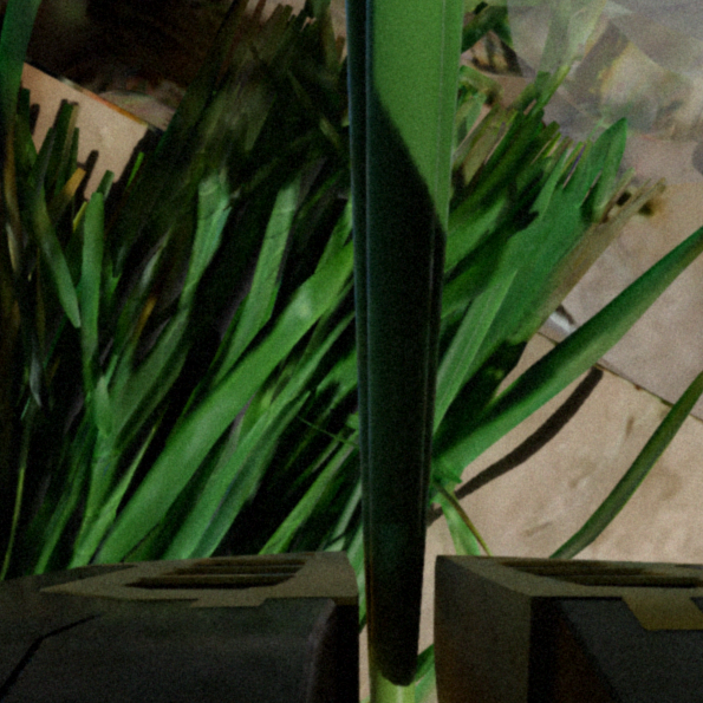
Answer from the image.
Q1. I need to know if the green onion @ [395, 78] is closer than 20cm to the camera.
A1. yes

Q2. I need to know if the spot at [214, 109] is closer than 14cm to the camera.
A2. no

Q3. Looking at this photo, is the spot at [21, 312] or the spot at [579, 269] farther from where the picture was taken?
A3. the spot at [579, 269]

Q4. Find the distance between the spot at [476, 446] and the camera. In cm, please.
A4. 23.9cm

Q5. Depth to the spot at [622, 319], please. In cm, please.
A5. 24.4cm

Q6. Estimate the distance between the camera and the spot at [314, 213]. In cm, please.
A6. 24.3cm

